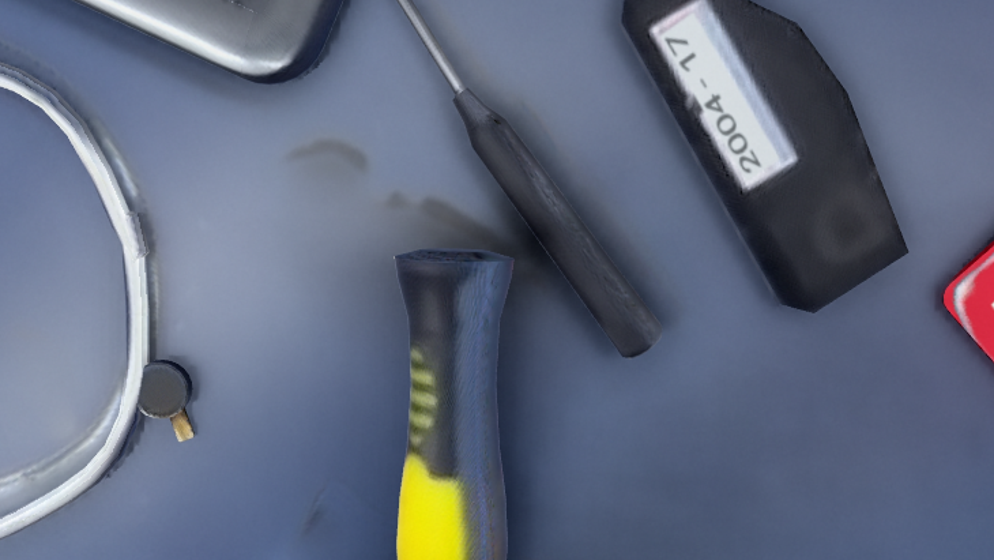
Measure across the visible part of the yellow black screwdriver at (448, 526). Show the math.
Real size ≈ 1.6 cm
Opposite edges: (397, 526), (506, 526)
Apparent size = 506 - 397 = 109 px
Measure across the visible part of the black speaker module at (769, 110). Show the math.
Real size ≈ 2.5 cm
Opposite edges: (692, 155), (834, 74)
Apparent size = √((834 - 692)² + (155 - 74)²) = 163 px
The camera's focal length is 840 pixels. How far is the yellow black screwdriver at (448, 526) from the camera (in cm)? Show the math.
Depth = focal length · real size / apparent size = 840 · 1.6 / 109 = 12.3 cm
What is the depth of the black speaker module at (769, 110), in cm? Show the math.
Depth = focal length · real size / apparent size = 840 · 2.5 / 163 = 12.9 cm
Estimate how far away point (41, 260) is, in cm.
14.4
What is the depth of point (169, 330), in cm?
14.7
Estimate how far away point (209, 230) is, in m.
0.14
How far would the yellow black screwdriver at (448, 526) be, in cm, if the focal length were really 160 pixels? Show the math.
Depth = focal length · real size / apparent size = 160 · 1.6 / 109 = 2.3 cm
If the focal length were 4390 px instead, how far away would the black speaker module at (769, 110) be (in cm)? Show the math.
Depth = focal length · real size / apparent size = 4390 · 2.5 / 163 = 67.3 cm
